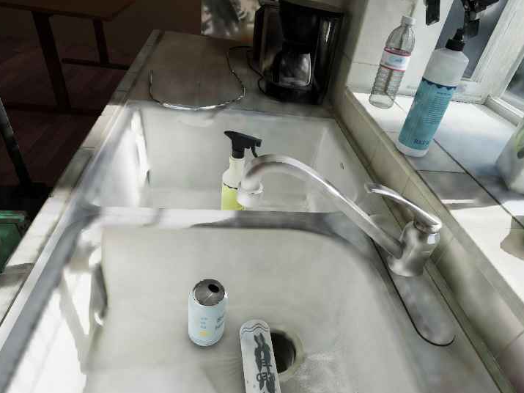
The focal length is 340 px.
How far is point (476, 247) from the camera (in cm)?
45.3
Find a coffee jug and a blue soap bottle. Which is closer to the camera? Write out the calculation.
Coffee jug: at (288, 60), depth ≈ 96.2 cm
Blue soap bottle: at (413, 129), depth ≈ 60.9 cm
Compare the depths: 60.9 < 96.2
Closer to the camera: blue soap bottle
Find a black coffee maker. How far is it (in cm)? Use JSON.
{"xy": [319, 26], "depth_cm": 91.8}
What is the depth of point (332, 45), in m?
0.909
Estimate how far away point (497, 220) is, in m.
0.512
